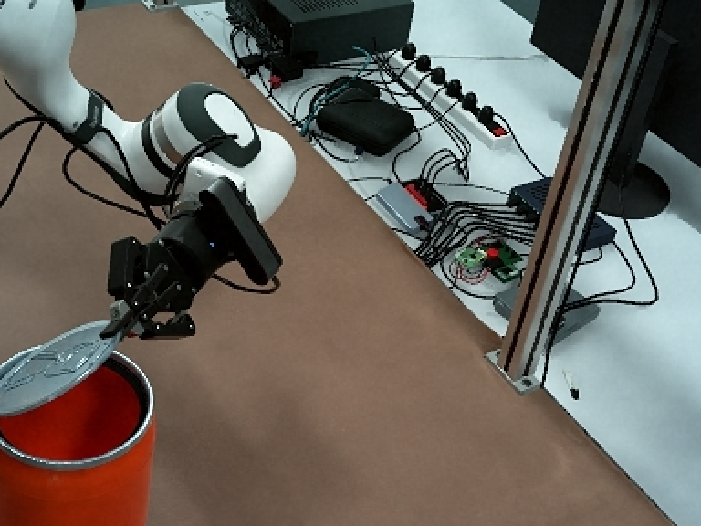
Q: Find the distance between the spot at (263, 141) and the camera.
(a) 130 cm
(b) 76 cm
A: (a) 130 cm
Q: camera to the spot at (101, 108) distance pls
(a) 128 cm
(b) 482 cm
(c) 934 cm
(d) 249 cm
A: (a) 128 cm
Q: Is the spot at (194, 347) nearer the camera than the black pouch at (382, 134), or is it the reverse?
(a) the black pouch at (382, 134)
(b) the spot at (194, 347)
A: (b) the spot at (194, 347)
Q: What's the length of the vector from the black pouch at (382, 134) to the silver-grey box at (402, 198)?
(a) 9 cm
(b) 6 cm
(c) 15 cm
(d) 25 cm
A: (c) 15 cm
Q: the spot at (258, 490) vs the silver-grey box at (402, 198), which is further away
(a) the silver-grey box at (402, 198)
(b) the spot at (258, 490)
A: (a) the silver-grey box at (402, 198)
